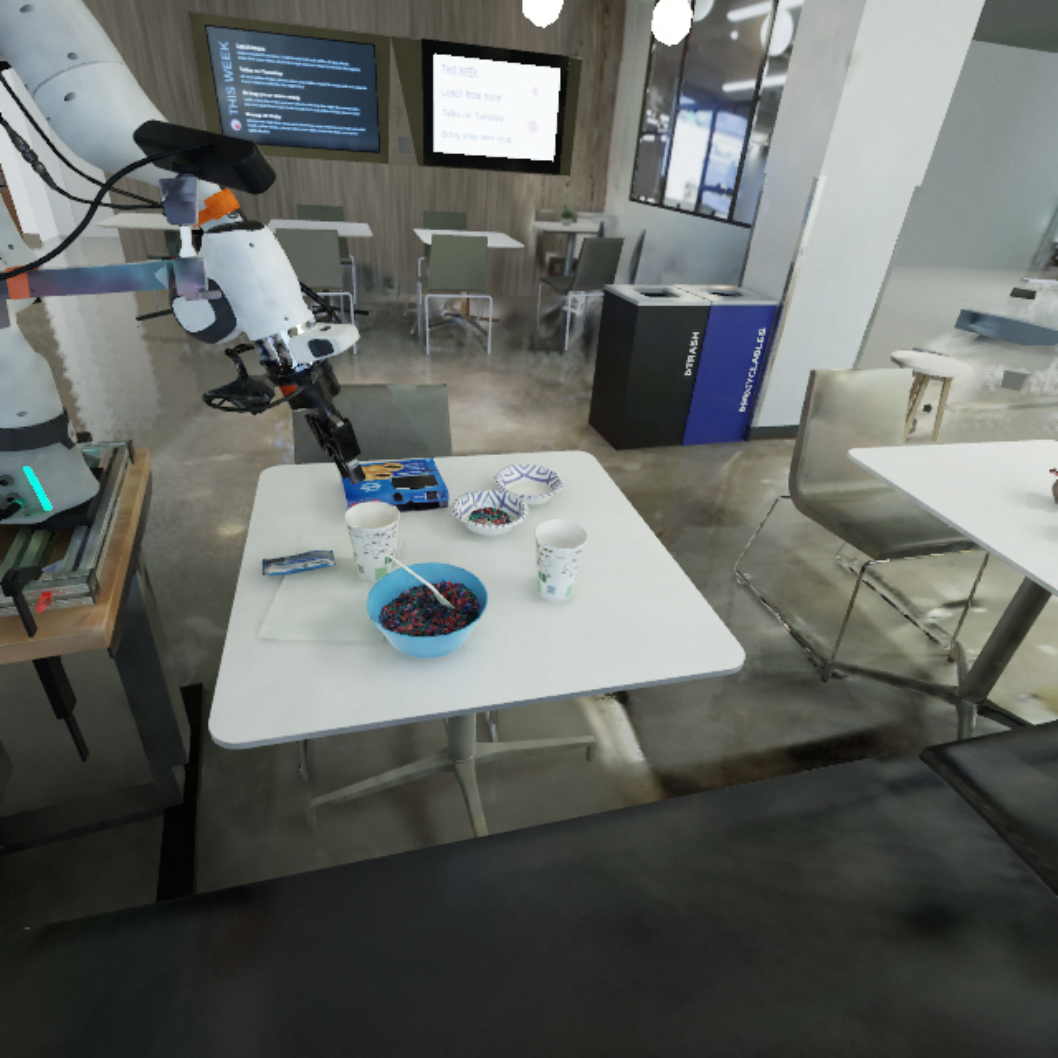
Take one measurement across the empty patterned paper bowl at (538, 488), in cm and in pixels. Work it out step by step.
True size ≈ 14.4 cm
Edges: (495, 484), (563, 484)
Apparent size = 563 − 495 = 68 px
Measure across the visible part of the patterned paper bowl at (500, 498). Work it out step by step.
True size ≈ 14.5 cm
Edges: (452, 512), (528, 512)
Apparent size = 528 − 452 = 76 px
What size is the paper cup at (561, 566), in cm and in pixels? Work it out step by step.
True size ≈ 13.4 cm
Edges: (561, 519), (561, 600)
Apparent size = 600 − 519 = 81 px
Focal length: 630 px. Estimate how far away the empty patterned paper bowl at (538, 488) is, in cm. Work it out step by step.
Distance from the camera = focal length × true size ÷ apparent size = 630 × 14.4 ÷ 68 = 133.4 cm
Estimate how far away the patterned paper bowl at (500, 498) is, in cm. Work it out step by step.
Distance from the camera = focal length × true size ÷ apparent size = 630 × 14.5 ÷ 76 = 120.2 cm
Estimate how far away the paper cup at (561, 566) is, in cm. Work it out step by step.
Distance from the camera = focal length × true size ÷ apparent size = 630 × 13.4 ÷ 81 = 104.2 cm
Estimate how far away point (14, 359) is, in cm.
88.1
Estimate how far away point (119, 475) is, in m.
1.158
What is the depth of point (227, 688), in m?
0.833
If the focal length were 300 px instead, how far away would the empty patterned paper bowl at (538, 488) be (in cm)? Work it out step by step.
Distance from the camera = focal length × true size ÷ apparent size = 300 × 14.4 ÷ 68 = 63.5 cm
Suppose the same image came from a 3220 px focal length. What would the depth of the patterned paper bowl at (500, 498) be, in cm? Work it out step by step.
Distance from the camera = focal length × true size ÷ apparent size = 3220 × 14.5 ÷ 76 = 614.3 cm
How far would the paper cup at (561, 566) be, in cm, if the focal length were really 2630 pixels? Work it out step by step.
Distance from the camera = focal length × true size ÷ apparent size = 2630 × 13.4 ÷ 81 = 435.1 cm
